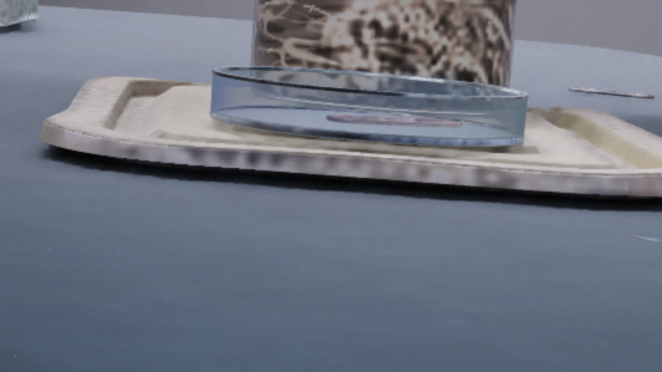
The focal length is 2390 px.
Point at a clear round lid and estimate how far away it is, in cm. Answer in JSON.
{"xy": [447, 121], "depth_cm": 43.0}
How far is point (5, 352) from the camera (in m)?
0.23
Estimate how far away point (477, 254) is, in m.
0.34
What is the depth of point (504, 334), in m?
0.27
